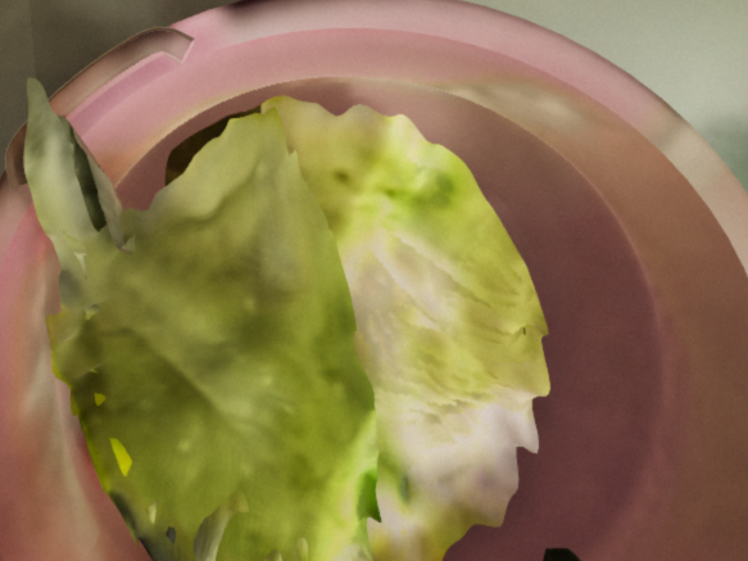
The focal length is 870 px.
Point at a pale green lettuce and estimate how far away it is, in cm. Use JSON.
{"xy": [270, 538], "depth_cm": 19.3}
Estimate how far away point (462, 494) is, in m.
0.207
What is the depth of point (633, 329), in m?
0.205
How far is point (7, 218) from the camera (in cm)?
15.3
